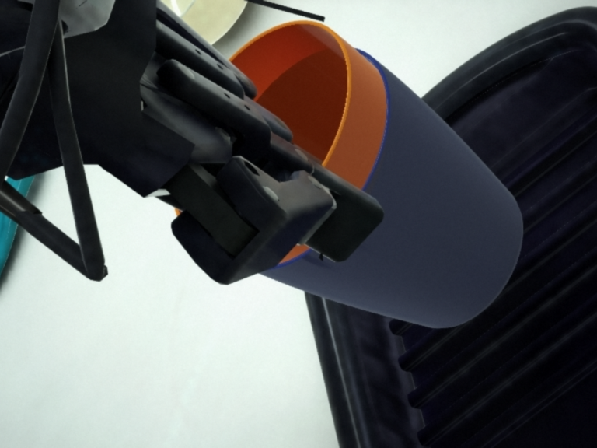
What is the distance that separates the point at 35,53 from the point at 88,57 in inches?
3.02

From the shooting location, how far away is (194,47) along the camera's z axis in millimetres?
725

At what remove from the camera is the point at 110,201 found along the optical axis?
108.2 centimetres

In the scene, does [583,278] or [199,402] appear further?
[199,402]

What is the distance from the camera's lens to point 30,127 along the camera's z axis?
25.81 inches

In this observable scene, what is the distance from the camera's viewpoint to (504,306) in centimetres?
86.7

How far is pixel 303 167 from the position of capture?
732 mm

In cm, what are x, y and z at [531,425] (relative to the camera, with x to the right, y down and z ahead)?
(7.6, 6.6, 83.3)

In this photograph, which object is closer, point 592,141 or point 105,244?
point 592,141

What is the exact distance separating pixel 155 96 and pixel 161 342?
343mm

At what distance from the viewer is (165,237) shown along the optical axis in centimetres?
104.0

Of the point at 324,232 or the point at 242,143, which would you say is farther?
the point at 324,232

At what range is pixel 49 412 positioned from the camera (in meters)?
1.048

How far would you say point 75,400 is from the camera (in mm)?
1038

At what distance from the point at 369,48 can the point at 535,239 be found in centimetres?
15.4

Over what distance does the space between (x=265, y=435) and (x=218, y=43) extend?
207 mm

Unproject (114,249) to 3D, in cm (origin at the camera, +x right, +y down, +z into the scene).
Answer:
(-7.7, 1.1, 106.4)

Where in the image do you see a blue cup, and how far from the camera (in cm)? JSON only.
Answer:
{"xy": [435, 230], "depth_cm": 79.2}
